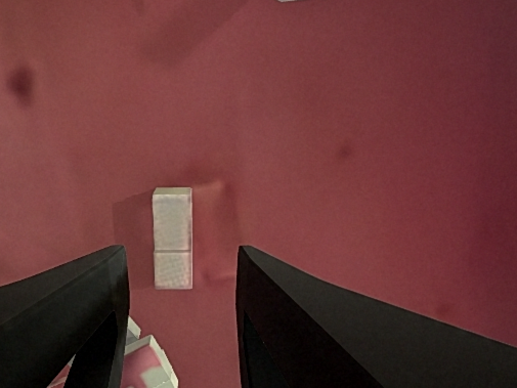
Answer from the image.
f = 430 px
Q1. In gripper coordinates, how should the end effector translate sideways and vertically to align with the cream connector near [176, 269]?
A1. left by 0.1 inches / down by 0.4 inches

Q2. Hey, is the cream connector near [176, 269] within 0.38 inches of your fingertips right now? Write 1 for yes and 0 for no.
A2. 0

